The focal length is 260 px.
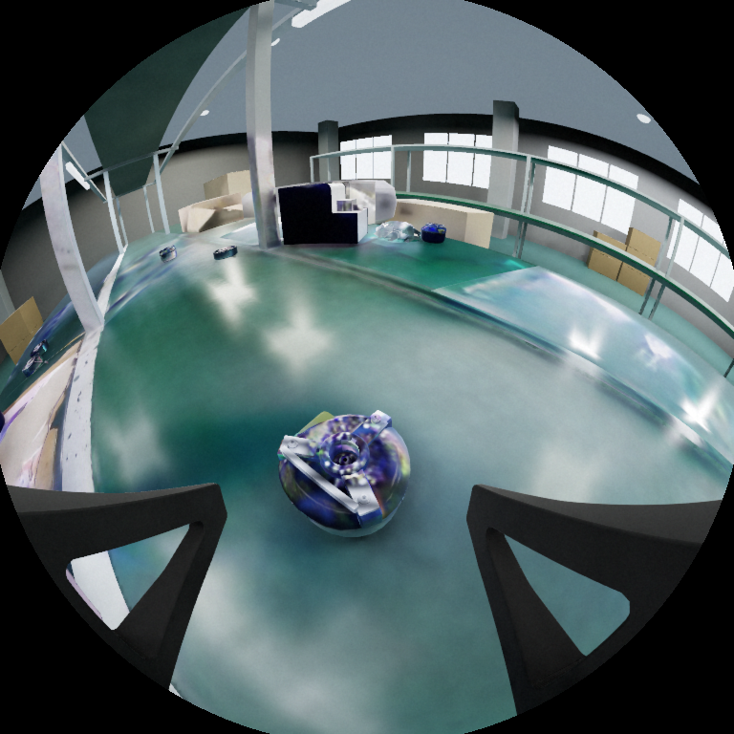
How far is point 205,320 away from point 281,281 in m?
0.140

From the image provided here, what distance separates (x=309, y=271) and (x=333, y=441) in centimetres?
36.8

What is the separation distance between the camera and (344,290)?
0.353m

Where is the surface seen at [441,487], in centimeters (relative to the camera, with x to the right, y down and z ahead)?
(4.4, 7.2, 14.0)

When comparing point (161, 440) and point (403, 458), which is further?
point (161, 440)

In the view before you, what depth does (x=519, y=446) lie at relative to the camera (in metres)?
0.158

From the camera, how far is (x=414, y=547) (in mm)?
114

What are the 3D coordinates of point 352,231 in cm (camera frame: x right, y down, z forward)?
(-3.3, -30.3, 53.2)

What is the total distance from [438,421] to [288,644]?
16.9 centimetres

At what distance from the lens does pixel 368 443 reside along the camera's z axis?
4.71 inches

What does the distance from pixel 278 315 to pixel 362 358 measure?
0.437ft

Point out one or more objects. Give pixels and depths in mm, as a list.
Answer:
- blue cylinder (329,461): 109 mm

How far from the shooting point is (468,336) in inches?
10.36

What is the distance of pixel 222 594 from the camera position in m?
0.085

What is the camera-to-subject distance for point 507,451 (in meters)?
0.156

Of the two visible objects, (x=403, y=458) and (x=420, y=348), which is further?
(x=420, y=348)

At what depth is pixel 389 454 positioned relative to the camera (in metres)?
0.117

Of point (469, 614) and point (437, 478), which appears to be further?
point (437, 478)
